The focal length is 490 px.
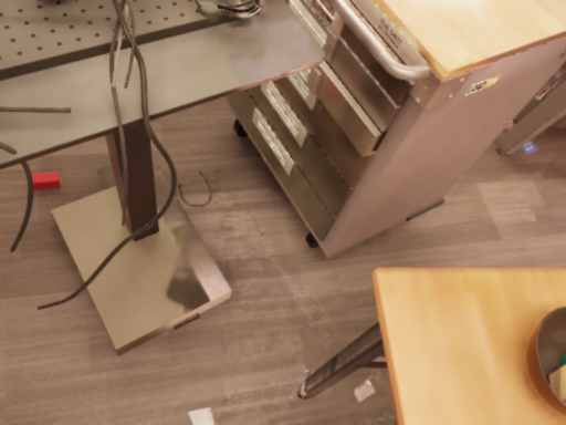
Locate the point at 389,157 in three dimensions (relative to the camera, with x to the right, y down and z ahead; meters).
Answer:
(0.225, -0.115, 1.042)

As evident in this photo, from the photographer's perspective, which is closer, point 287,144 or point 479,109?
point 479,109

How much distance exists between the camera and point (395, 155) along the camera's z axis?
103.0cm

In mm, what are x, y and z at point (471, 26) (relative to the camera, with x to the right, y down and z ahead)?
(346, -342, 907)

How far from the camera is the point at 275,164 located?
1.500 metres

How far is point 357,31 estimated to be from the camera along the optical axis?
882 millimetres

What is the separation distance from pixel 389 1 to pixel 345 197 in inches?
18.86

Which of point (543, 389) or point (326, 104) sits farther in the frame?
point (326, 104)

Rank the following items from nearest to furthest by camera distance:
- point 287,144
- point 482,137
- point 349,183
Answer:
point 349,183 < point 482,137 < point 287,144

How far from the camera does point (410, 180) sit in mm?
1249

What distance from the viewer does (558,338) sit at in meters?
0.785

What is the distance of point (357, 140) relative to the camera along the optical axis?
3.464 ft

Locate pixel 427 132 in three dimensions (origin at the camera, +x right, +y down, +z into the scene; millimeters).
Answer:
(297, -165, 1016)

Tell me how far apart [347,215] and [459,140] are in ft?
1.068

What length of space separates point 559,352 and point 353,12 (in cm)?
66.7

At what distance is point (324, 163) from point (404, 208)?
0.341 metres

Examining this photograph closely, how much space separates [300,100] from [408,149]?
33.1 centimetres

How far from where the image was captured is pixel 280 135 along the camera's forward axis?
4.609 ft

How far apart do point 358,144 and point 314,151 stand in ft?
0.752

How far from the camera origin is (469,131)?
1.162 metres

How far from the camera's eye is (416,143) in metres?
1.036

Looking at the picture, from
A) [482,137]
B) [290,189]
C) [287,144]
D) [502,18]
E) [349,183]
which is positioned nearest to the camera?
[502,18]

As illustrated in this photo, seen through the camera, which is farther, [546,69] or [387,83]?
[546,69]
